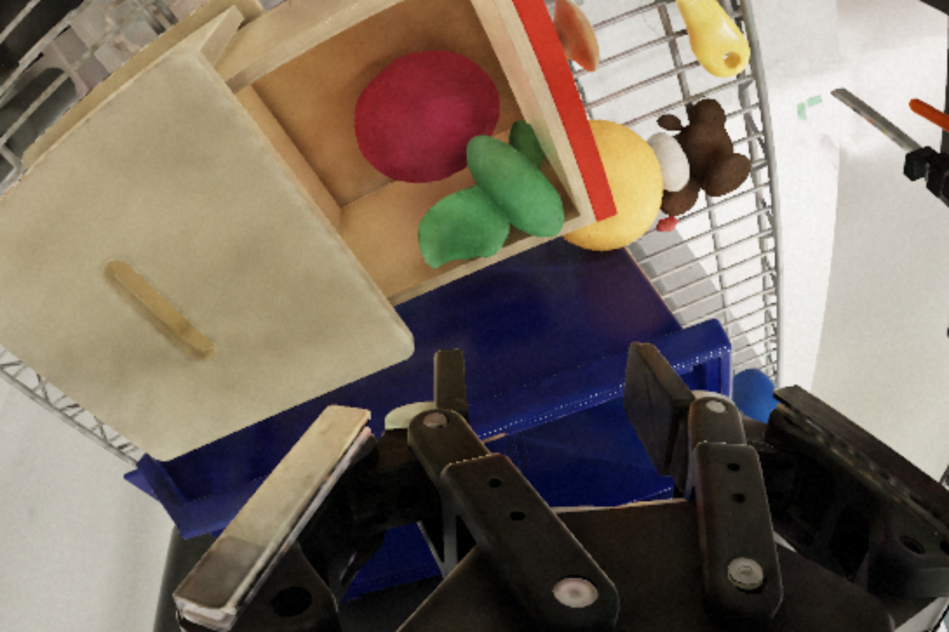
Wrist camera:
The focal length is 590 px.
Input: how do i move the hand so it points straight at the yellow knife, left/right and up/down
Output: 9.4 cm right, 13.1 cm up
Input: how much further forward from the gripper tips to the dark brown plush toy near <692, 171>
Output: 15.1 cm
Input: What is the lateral distance, with direction, from the gripper tips to the dark brown plush toy near <692, 171>?
Output: 10.6 cm right
Input: Say the move that gets the fingers lined up with the surface at <265, 472>.
Output: 11.8 cm left, 10.2 cm down
Input: Is the surface at <265, 472> still farther away than 6.7 cm along the line the tool tip is pointing?
Output: Yes
Input: Along the approach direction, how far must the gripper still advance to reach the surface at <502, 133>?
Output: 14.5 cm
Input: How far forward along the approach axis does the yellow knife sit relative to the gripper's fingertips?
Output: 12.7 cm
Input: In this wrist-cam shot, is the surface at <108, 345> right of the fingers?
Output: No
